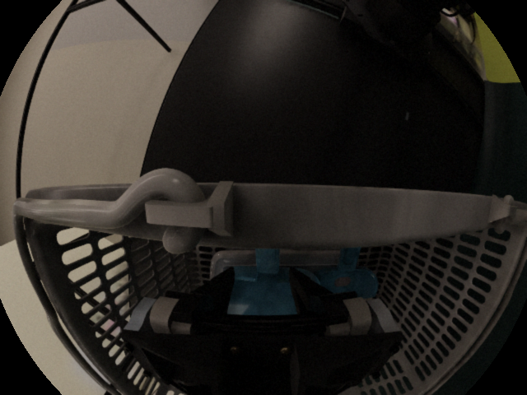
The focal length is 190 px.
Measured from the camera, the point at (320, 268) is 23.3 cm away.
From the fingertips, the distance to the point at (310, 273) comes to 7.4 cm.
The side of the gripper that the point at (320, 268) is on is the right.
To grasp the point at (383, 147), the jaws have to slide right.
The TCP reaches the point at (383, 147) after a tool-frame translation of 21.0 cm right, 13.7 cm up and 14.0 cm forward.
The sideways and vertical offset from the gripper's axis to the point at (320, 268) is 7.6 cm right and 3.0 cm down.
